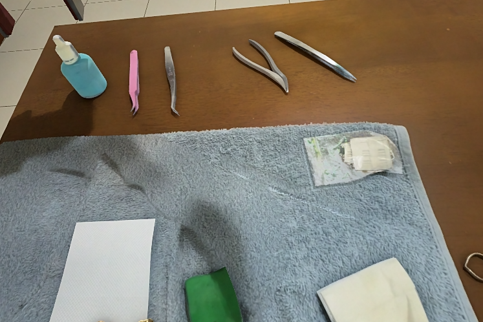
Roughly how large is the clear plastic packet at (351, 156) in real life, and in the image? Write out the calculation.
Physical span: about 7.3 cm
Opposite edges: (309, 162), (398, 150)
Apparent span = sqrt((398 - 309)^2 + (162 - 150)^2) = 90 px
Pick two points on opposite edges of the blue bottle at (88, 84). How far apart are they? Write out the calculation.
Physical span: about 4.2 cm
Opposite edges: (75, 64), (97, 96)
Apparent span = sqrt((97 - 75)^2 + (96 - 64)^2) = 39 px
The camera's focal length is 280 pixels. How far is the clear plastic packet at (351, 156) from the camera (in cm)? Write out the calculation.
Distance = focal length * physical span / apparent span = 280 * 7.3 / 90 = 22.7 cm
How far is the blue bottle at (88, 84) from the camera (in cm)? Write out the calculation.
Distance = focal length * physical span / apparent span = 280 * 4.2 / 39 = 30.2 cm
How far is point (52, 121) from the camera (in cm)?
32.2
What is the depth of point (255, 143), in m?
0.264
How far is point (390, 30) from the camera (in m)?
0.344
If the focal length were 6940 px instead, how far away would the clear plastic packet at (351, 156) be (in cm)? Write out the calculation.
Distance = focal length * physical span / apparent span = 6940 * 7.3 / 90 = 562.9 cm
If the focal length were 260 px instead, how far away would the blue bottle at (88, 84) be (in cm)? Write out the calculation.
Distance = focal length * physical span / apparent span = 260 * 4.2 / 39 = 28.0 cm
